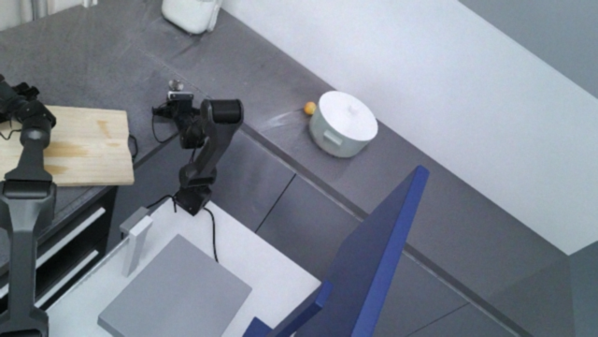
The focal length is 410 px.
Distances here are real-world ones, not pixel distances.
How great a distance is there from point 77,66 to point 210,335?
96.0 cm

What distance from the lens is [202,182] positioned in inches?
48.14

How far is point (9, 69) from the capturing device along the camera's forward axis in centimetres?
123.6

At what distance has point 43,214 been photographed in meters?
0.80

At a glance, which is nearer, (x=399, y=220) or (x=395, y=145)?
(x=399, y=220)

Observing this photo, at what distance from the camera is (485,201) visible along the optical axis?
6.156ft

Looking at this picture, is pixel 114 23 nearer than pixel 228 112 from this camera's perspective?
No

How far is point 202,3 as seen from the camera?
1597 mm

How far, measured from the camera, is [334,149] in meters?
1.57

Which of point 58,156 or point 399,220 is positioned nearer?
point 399,220

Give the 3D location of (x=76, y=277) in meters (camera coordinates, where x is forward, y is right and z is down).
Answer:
(1.474, -0.799, 0.390)

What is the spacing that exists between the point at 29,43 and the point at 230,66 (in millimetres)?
692

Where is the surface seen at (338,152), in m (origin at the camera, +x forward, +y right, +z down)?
(1.579, 0.153, -0.063)

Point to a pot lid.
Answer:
(336,106)

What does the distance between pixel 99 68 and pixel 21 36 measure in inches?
9.74

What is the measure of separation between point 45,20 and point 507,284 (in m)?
1.95

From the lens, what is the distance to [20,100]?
100.0 centimetres

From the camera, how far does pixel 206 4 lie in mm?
1607
